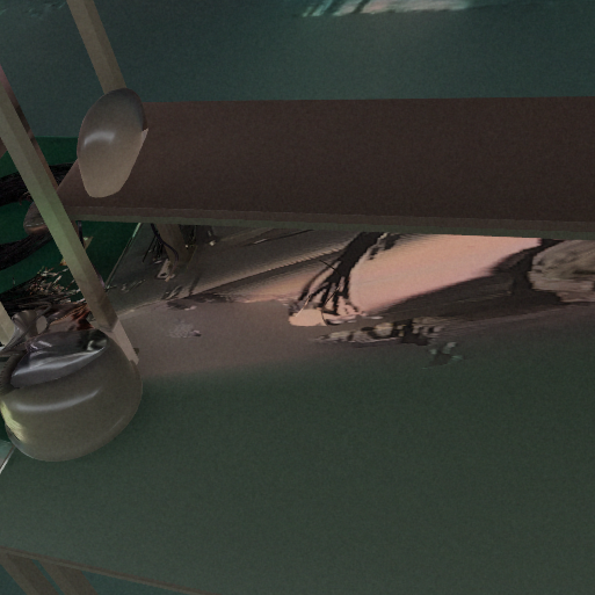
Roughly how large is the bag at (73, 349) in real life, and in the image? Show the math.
Real size ≈ 18.4 cm
Opposite edges: (17, 364), (109, 341)
Apparent size = √((109 - 17)² + (364 - 341)²) = 95 px
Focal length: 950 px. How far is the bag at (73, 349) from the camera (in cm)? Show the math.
Distance = focal length · real size / apparent size = 950 · 18.4 / 95 = 184.0 cm
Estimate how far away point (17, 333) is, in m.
1.955
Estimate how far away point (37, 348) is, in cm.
184.6
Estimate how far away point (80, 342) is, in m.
1.838
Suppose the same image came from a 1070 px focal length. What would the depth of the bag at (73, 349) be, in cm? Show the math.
Distance = focal length · real size / apparent size = 1070 · 18.4 / 95 = 207.2 cm
